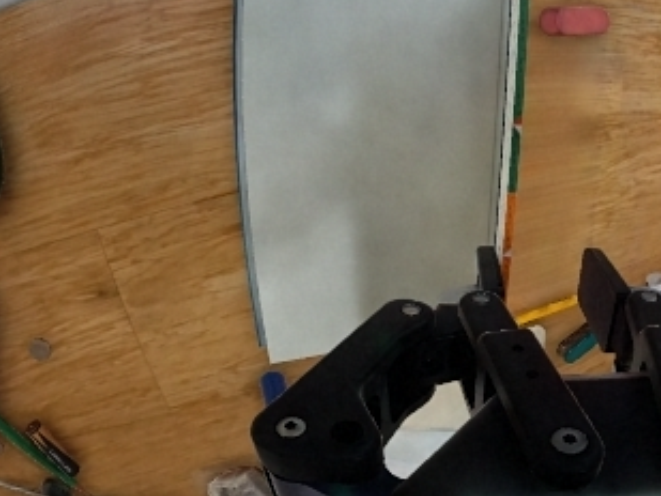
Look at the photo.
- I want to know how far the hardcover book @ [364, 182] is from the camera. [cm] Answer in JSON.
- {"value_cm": 26}
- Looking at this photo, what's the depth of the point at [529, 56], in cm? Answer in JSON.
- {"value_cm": 28}
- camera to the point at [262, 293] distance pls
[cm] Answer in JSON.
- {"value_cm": 27}
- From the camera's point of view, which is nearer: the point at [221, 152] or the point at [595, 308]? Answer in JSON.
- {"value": "point at [595, 308]"}
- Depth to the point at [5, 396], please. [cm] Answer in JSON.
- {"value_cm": 28}
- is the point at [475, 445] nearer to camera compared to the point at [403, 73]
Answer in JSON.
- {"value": true}
